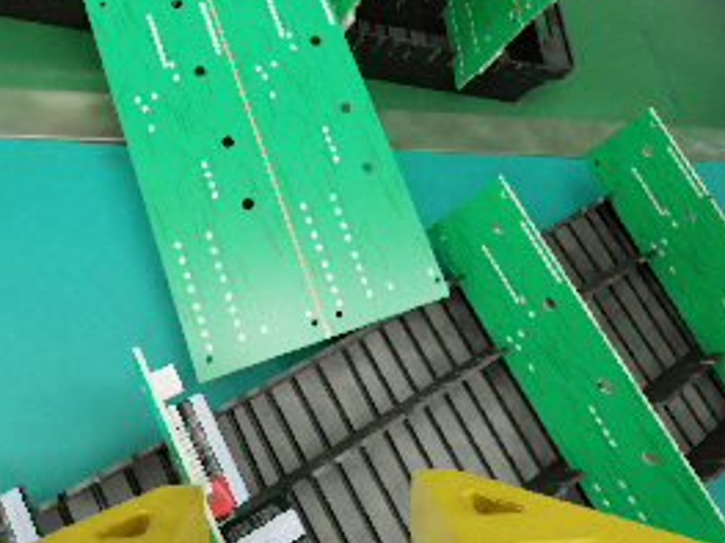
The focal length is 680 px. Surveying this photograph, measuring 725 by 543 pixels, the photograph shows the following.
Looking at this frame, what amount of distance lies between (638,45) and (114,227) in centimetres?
42.5

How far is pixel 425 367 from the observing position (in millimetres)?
332

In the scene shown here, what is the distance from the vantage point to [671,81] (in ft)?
1.725

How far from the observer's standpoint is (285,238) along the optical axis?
0.296 metres

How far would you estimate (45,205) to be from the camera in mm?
288

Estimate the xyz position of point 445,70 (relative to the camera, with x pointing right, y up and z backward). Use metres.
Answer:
(0.048, 0.123, -0.403)

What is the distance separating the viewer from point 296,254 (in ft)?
0.968

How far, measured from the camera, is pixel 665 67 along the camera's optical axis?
53.0cm

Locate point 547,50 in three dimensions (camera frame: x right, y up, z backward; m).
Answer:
(0.117, 0.144, -0.436)

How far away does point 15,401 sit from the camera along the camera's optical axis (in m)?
0.260

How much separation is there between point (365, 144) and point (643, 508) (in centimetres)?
19.1

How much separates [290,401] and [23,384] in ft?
0.359

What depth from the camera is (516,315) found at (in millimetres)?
310

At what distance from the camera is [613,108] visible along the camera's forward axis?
0.487 meters

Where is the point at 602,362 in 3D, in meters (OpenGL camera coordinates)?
(0.094, -0.034, -0.285)

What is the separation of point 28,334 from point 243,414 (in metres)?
0.094
